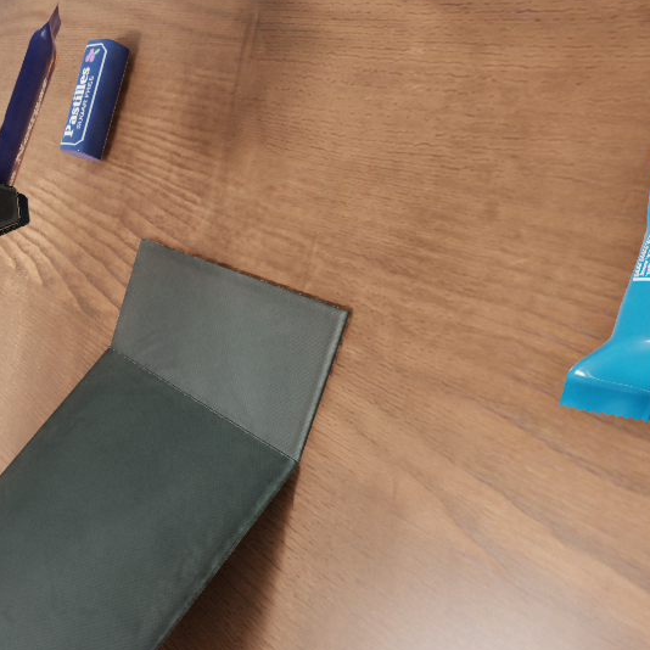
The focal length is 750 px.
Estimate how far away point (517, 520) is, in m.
0.268
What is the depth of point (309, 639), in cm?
33.0
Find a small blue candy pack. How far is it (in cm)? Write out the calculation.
Position in the image: (99, 97)
Endpoints: (78, 158), (110, 39)
Span in the image = √((110 - 78)² + (158 - 39)²) = 123 px
Real span ≈ 8.2 cm
Depth = focal length × real span / span in the image = 750 × 8.2 / 123 = 50.0 cm
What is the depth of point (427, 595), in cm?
29.0
